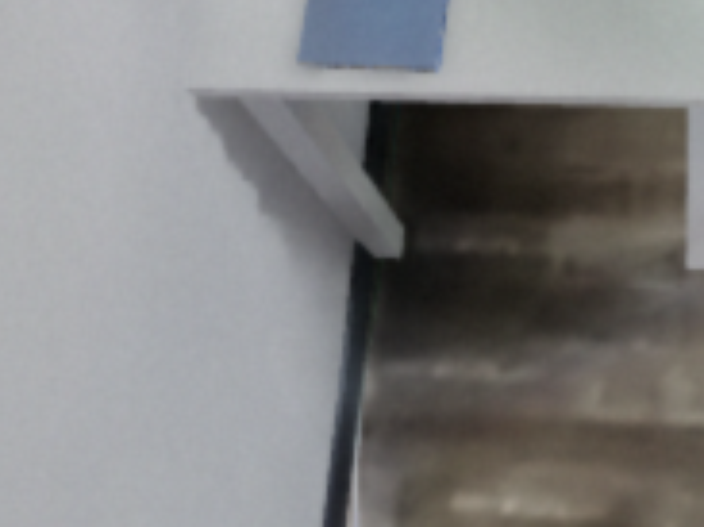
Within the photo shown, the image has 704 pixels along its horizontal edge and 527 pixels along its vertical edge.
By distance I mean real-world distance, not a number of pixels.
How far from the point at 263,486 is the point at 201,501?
19.4cm

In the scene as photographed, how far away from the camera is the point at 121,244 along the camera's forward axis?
4.136 ft

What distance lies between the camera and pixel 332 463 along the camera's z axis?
1.927 meters

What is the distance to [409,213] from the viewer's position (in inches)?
81.98

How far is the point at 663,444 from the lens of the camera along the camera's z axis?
1894 mm

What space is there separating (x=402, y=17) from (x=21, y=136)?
1.382 feet

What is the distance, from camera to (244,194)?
1.553 meters

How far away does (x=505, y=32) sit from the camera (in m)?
1.301

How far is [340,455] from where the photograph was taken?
1944 millimetres

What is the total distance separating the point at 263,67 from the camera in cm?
136.1

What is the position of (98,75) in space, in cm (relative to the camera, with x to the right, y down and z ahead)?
(-22.5, -17.1, 119.9)

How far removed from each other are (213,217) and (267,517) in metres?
0.431

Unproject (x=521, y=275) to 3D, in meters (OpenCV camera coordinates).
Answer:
(0.264, 0.018, 2.011)

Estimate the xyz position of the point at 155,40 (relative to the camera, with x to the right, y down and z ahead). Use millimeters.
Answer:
(-191, -222, 1307)

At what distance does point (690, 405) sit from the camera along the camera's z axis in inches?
74.66
